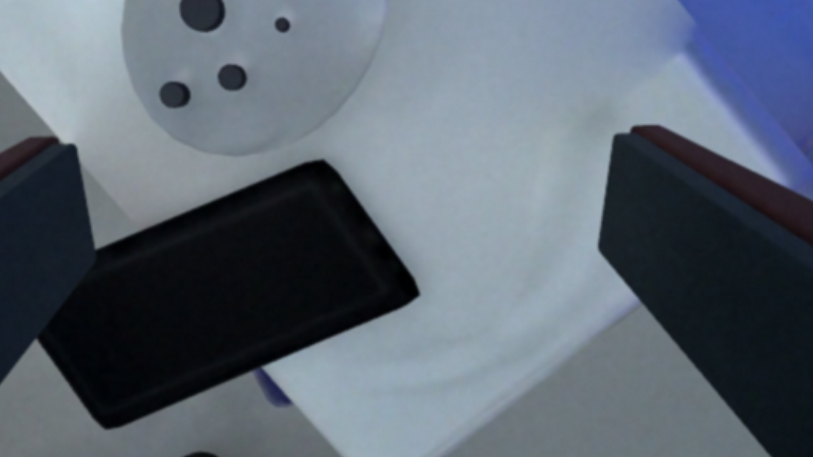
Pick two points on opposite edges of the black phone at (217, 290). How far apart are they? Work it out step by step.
Actual span ~ 13.7 cm
Endpoints: (52, 361), (375, 224)
Apparent span = sqrt((375 - 52)**2 + (361 - 224)**2) = 351 px
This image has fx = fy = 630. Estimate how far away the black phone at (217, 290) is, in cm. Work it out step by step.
Distance from the camera = focal length * actual span / apparent span = 630 * 13.7 / 351 = 24.6 cm
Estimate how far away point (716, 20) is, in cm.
28.8
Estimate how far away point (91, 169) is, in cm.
24.3
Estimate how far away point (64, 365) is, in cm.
24.5
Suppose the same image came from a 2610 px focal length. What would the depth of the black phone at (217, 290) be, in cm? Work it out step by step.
Distance from the camera = focal length * actual span / apparent span = 2610 * 13.7 / 351 = 101.9 cm
